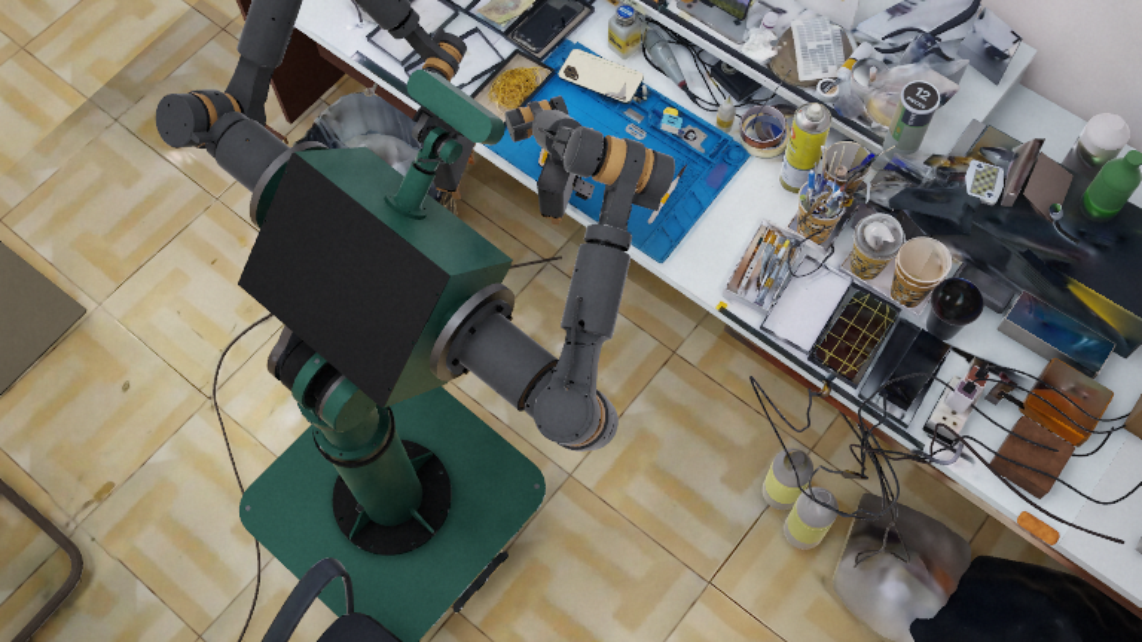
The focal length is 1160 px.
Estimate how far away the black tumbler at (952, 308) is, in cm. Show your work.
True size ≈ 8.2 cm
Endpoints: (935, 286), (965, 325)
Size in the image = sqrt((965 - 935)^2 + (325 - 286)^2) = 49 px
Depth = focal length * true size / size in the image = 1160 * 8.2 / 49 = 194.1 cm
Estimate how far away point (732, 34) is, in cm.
221.7
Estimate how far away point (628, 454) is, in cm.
274.5
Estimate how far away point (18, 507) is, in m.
2.70
